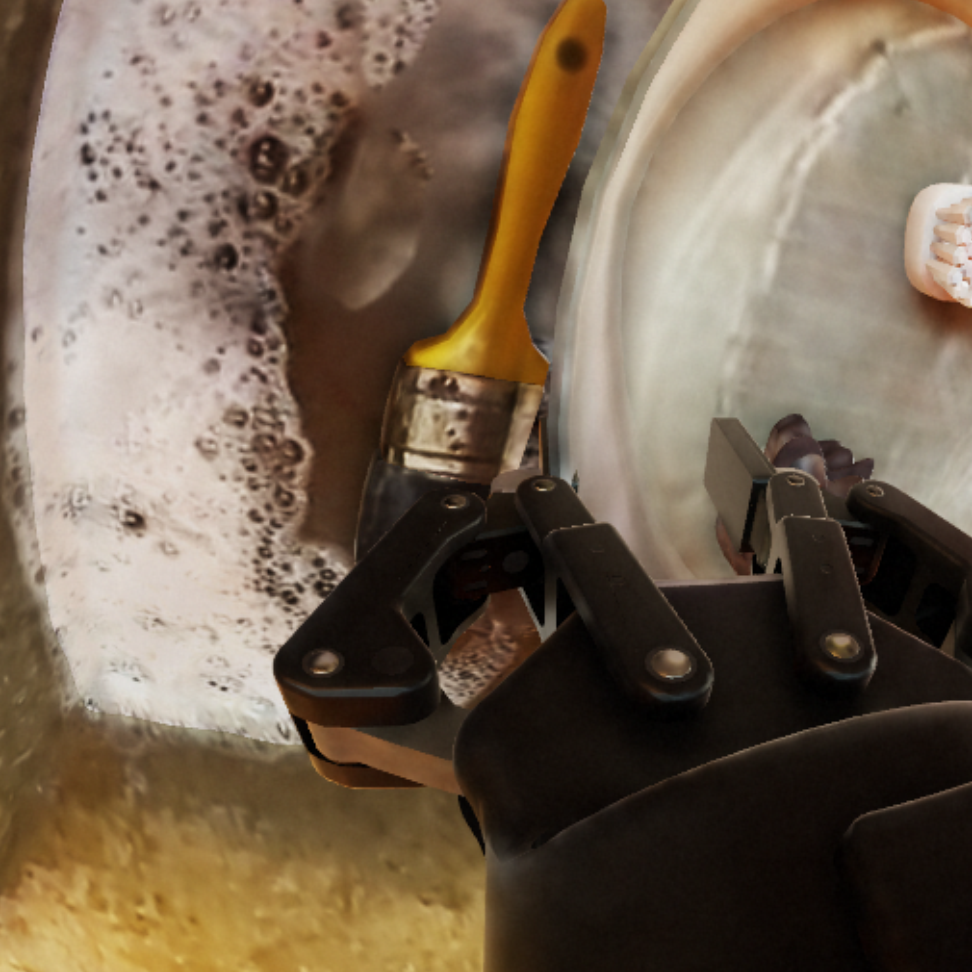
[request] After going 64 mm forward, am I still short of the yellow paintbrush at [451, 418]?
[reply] nope
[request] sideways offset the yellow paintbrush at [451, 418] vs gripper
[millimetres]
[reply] 58 mm to the left
